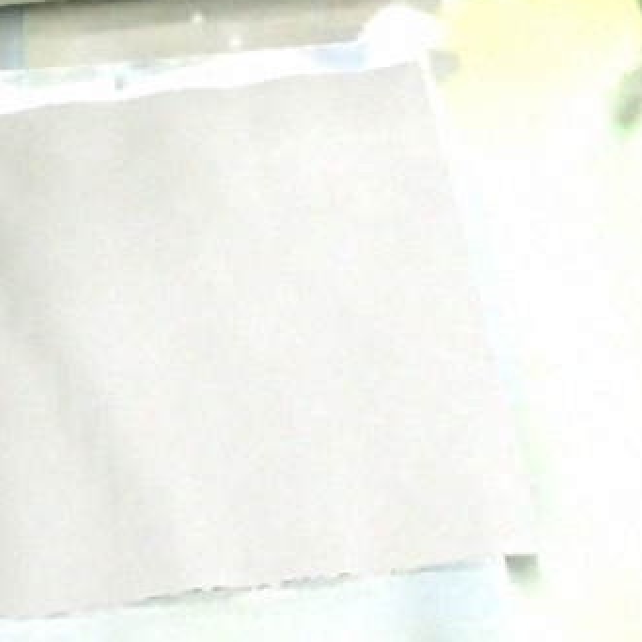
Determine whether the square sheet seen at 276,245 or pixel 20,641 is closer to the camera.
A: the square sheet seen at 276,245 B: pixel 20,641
B
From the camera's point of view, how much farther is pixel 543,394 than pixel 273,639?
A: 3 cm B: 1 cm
A
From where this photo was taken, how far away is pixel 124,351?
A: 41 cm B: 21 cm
B
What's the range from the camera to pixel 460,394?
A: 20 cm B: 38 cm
A
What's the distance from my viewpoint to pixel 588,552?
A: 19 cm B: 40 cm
A
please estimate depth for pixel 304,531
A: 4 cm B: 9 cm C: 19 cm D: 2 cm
C
